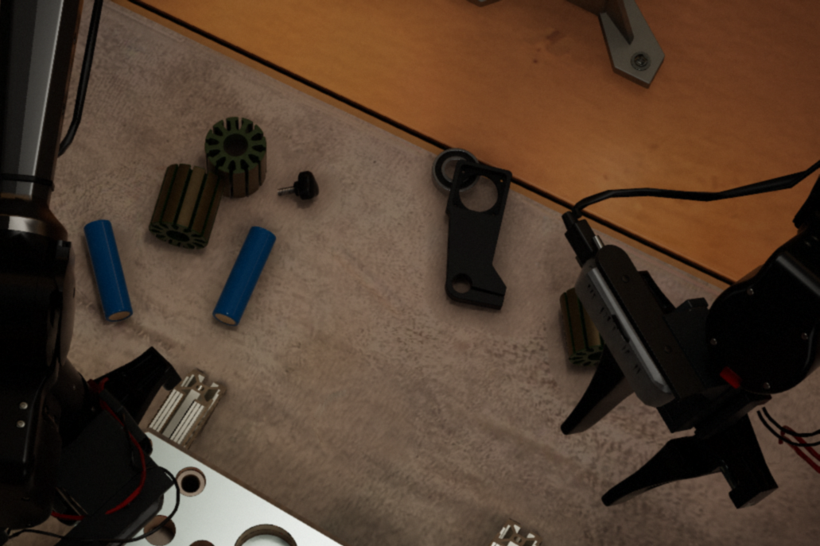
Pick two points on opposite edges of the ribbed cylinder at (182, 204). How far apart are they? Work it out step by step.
Physical size ≈ 3.9 cm
Edges: (157, 197), (216, 215)
Size in pixels = √((216 − 157)² + (215 − 197)²) = 62 px
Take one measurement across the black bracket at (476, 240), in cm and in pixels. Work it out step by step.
Physical size ≈ 9.5 cm
Edges: (473, 305), (480, 163)
Size in pixels = √((480 − 473)² + (305 − 163)²) = 142 px
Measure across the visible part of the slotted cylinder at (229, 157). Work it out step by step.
Physical size ≈ 3.9 cm
Edges: (205, 157), (266, 157)
Size in pixels = 266 − 205 = 61 px
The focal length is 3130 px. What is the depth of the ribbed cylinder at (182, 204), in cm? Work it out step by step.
Depth = focal length × physical size ÷ size in pixels = 3130 × 3.9 ÷ 62 = 196.9 cm
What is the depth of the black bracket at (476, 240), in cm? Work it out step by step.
Depth = focal length × physical size ÷ size in pixels = 3130 × 9.5 ÷ 142 = 209.4 cm
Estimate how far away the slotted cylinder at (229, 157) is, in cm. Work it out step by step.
Depth = focal length × physical size ÷ size in pixels = 3130 × 3.9 ÷ 61 = 200.1 cm
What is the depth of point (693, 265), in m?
2.053
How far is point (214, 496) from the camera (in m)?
1.916
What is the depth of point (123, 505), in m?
1.719
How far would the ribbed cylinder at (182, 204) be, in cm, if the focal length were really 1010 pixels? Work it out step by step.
Depth = focal length × physical size ÷ size in pixels = 1010 × 3.9 ÷ 62 = 63.5 cm
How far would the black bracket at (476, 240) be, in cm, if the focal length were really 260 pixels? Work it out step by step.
Depth = focal length × physical size ÷ size in pixels = 260 × 9.5 ÷ 142 = 17.4 cm
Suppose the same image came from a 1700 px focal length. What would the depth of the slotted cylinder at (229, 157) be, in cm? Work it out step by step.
Depth = focal length × physical size ÷ size in pixels = 1700 × 3.9 ÷ 61 = 108.7 cm
